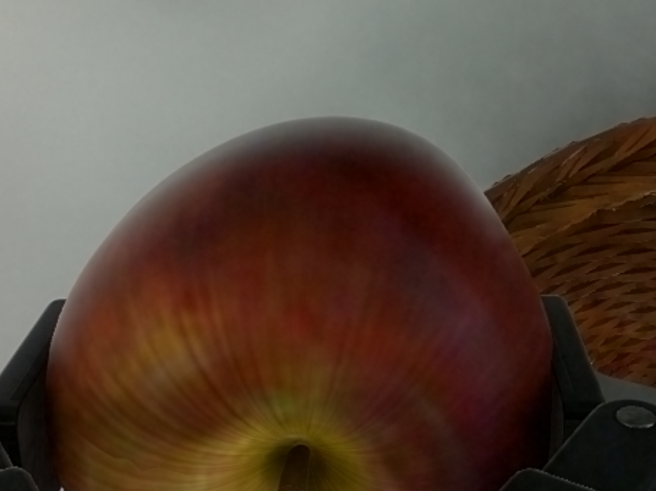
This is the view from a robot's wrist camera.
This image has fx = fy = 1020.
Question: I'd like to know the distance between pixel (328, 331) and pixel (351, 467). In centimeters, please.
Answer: About 2.5 cm.

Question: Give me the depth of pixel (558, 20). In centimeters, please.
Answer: The camera is 28.1 cm from pixel (558, 20).

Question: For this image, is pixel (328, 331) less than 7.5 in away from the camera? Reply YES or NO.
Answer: YES

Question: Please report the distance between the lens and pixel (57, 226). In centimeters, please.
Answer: The camera is 31.3 cm from pixel (57, 226).

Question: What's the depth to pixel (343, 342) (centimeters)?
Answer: 13.0 cm.

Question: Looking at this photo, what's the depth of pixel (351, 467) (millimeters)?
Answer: 145 mm from the camera.

